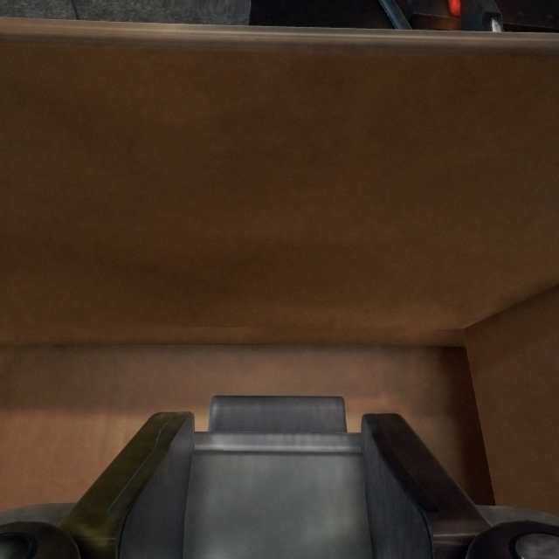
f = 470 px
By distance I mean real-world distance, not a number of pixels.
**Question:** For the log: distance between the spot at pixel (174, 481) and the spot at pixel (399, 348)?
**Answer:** 11.0 inches

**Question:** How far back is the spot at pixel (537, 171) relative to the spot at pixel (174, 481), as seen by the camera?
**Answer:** 2.4 inches

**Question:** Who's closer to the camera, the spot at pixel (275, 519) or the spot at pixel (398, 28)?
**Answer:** the spot at pixel (275, 519)

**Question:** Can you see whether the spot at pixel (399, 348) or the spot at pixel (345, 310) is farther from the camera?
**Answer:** the spot at pixel (399, 348)

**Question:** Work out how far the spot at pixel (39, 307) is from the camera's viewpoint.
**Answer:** 8.5 inches

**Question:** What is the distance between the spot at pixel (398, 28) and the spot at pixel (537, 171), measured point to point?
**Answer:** 12.5 inches

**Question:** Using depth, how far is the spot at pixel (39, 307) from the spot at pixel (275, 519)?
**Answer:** 7.1 inches

